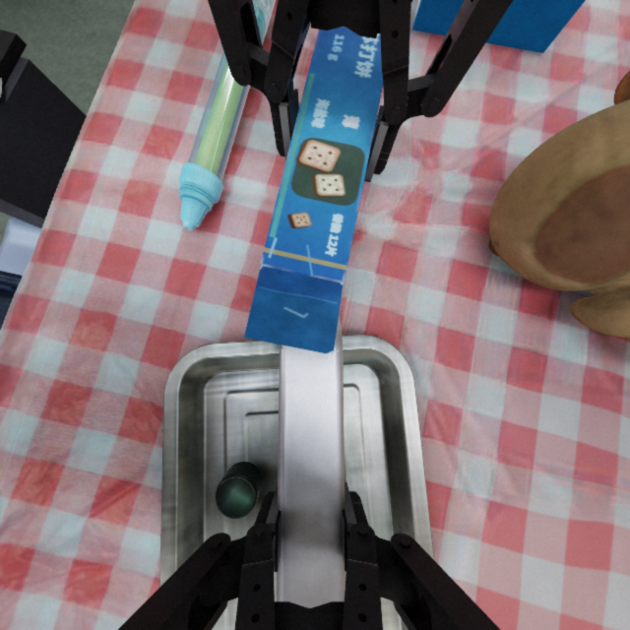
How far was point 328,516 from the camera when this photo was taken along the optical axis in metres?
0.123

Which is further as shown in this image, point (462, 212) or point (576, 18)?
point (576, 18)

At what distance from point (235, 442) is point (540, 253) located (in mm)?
248

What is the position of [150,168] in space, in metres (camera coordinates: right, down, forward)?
(-0.152, -0.134, 0.206)

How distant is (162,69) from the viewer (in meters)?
0.221

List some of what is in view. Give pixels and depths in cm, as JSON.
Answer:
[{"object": "blue cookie box", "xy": [317, 237], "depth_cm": 13.7}, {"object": "toy water gun", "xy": [220, 122], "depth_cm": 18.2}]

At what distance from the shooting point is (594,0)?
229mm

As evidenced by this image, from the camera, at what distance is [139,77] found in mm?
220

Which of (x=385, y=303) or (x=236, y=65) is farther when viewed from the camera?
(x=385, y=303)

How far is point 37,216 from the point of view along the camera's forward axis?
0.872ft

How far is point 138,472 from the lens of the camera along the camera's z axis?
0.177 m

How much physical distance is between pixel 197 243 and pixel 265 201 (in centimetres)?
7.1

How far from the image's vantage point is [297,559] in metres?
0.120

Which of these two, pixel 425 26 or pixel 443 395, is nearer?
pixel 443 395

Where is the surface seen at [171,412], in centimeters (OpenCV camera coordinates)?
(-10.5, 7.2, 16.4)

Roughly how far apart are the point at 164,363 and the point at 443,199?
0.929ft

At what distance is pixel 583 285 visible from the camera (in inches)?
5.60

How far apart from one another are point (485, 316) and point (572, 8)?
0.271m
